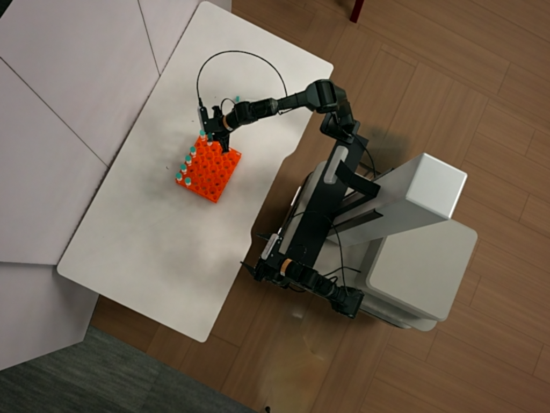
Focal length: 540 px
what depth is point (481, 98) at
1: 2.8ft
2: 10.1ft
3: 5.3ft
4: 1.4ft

2: 10.1ft

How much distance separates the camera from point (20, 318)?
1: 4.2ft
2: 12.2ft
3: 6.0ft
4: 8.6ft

3: 6.0ft

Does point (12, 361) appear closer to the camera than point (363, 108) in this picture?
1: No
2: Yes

2: Yes

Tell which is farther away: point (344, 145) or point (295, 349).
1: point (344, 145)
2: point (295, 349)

2: point (295, 349)

